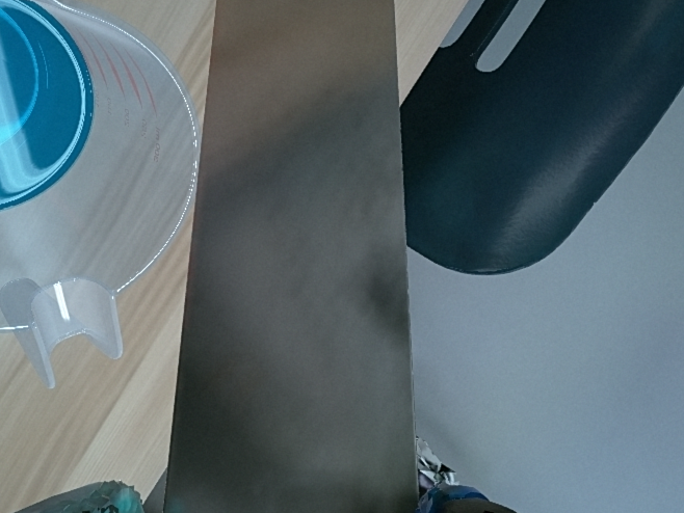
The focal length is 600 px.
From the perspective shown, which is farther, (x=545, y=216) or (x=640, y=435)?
(x=640, y=435)

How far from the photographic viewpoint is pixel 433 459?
55.06 inches

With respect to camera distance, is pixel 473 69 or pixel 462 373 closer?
pixel 473 69

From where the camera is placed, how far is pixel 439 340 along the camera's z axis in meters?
1.566

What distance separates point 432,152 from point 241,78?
15.49 inches

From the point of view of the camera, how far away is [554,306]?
1251mm

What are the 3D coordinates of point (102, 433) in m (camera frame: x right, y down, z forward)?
(-0.141, 0.105, 0.351)

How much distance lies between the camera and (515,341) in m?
1.367

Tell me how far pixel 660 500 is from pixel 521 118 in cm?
105.9

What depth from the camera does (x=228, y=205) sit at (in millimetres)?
125

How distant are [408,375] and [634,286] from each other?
3.674ft

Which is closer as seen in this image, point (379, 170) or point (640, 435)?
point (379, 170)

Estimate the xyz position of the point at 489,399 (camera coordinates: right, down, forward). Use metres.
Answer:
(0.369, 0.359, 1.500)

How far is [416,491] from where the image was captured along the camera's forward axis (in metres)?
0.102

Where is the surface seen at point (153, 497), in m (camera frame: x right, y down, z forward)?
(-0.553, 0.708, 1.739)

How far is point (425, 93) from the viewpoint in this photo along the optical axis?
21.14 inches

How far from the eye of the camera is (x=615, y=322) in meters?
1.155

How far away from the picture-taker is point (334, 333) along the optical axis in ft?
0.371

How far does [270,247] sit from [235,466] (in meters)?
0.042

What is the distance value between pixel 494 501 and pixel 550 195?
135.9cm

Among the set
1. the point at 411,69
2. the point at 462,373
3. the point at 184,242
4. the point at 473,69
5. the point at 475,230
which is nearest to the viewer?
the point at 184,242

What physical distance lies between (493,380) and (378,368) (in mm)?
1431

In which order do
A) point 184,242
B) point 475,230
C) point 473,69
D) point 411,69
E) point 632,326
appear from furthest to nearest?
point 632,326 > point 473,69 > point 475,230 > point 411,69 > point 184,242
